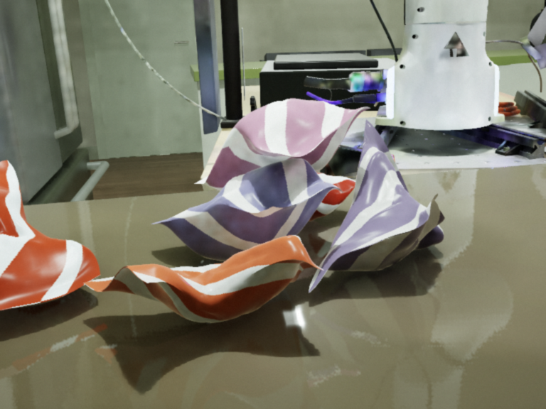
Input: Tell me how far into the scene the purple striped snack packet located at (382, 215) sits, measured from the camera. Use m.
Output: ~0.293 m
Input: Taking 2.7 m as the threshold, is the black rectangular slab located at (367, 62) beyond it from the camera?
Output: No
Input: Please estimate how far the purple striped snack packet located at (382, 215) lies from the black rectangular slab located at (367, 62). Use m.
Output: ~1.054 m
Input: What depth does the camera see the surface at (427, 303) at? Use m.
Output: ~0.263 m
